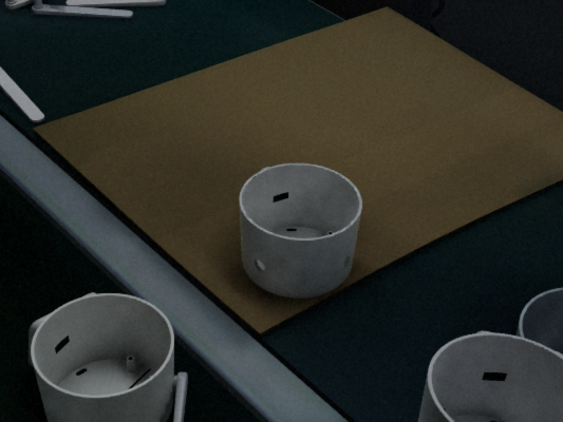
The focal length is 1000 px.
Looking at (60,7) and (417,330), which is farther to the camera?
(60,7)

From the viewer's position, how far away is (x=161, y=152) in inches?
33.67

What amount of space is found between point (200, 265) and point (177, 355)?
3.12 inches

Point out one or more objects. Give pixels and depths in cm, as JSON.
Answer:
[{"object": "tan sheet", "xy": [415, 160], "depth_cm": 85.9}, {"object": "white round housing", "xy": [303, 202], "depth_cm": 76.8}, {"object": "white stick", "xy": [29, 111], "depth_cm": 89.9}]

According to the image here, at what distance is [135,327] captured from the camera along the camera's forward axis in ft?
2.184

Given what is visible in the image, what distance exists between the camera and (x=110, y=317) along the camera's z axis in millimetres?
664

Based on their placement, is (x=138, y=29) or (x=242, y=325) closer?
(x=242, y=325)

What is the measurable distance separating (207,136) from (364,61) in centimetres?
19.9

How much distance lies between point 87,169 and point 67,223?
0.209ft

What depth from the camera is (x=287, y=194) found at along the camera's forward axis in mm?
763

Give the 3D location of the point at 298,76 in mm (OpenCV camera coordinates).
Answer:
(16, -129, 958)

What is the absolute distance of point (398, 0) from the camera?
1.112 meters

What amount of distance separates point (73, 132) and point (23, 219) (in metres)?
0.107

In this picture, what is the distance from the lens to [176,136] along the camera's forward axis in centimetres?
87.4

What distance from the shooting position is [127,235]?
2.548ft

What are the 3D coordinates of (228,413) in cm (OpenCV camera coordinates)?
(-3.5, 13.3, 65.8)

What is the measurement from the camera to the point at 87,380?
672mm

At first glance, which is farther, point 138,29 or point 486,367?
point 138,29
